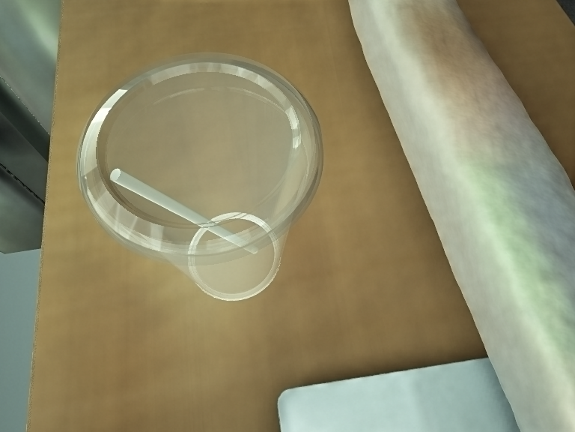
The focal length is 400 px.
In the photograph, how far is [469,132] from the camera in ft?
0.70

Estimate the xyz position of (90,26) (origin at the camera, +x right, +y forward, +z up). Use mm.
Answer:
(-178, 360, 170)

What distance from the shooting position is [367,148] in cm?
30.6

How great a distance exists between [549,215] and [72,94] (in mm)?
342

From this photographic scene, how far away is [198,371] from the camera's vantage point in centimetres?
23.5

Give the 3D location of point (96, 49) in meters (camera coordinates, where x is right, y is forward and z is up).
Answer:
(-0.166, 0.348, 0.144)

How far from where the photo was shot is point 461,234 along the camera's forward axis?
20.8 cm

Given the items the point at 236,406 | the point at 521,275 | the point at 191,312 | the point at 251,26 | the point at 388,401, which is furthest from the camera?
the point at 251,26

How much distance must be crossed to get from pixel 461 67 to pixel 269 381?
0.708 ft

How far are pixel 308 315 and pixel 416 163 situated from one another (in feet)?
0.38

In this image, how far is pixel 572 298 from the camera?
0.560ft

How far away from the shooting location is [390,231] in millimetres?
276

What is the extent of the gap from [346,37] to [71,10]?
0.25 metres

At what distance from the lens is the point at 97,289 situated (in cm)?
25.5

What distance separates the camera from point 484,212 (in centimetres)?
19.5

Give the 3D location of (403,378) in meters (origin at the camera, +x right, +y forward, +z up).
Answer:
(0.061, 0.212, -0.086)

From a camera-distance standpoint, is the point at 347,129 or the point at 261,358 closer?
the point at 261,358

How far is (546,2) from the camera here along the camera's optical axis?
38.4cm

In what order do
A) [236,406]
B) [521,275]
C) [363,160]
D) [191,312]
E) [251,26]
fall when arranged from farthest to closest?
[251,26], [363,160], [191,312], [236,406], [521,275]

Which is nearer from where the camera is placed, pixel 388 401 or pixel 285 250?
pixel 388 401

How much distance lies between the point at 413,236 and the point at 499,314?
0.10m

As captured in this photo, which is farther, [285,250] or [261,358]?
[285,250]

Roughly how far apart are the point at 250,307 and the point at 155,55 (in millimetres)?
235
